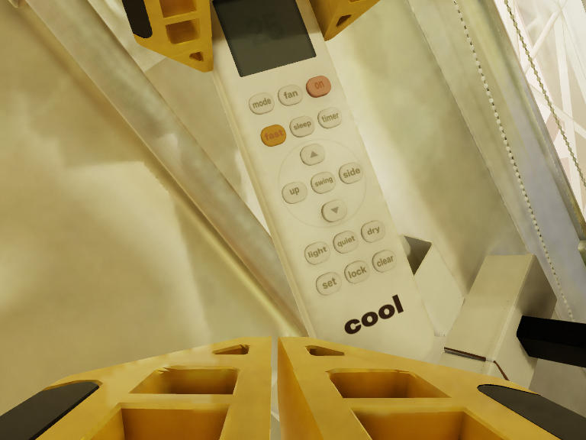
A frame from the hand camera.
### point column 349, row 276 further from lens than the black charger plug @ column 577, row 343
No.

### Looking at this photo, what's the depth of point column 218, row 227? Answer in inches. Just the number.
8.3

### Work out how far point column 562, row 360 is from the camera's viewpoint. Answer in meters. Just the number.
0.348

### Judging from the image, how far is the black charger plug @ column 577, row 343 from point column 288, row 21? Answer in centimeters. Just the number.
33.0

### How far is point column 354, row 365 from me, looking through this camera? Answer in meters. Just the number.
0.053

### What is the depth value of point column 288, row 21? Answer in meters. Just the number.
0.154

